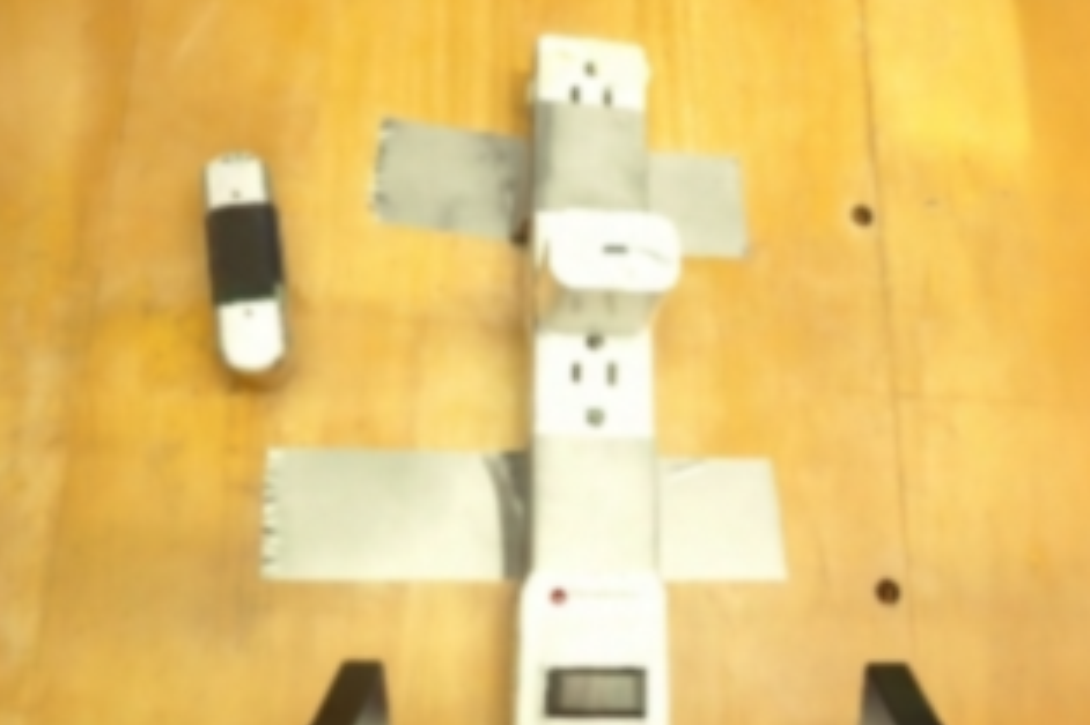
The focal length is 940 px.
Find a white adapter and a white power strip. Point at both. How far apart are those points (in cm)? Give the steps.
White adapter: at (605, 282), depth ≈ 29.7 cm
White power strip: at (626, 633), depth ≈ 31.1 cm
Offset across the image ≈ 11.3 cm
Depth offset = 31.1 - 29.7 = 1.4 cm
Straight-line distance = sqrt(offset across the image^2 + depth offset^2) = sqrt(11.3^2 + 1.4^2) = 11.4 cm
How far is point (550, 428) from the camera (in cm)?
32.6
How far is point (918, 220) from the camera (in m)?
0.41
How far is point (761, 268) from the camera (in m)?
0.39
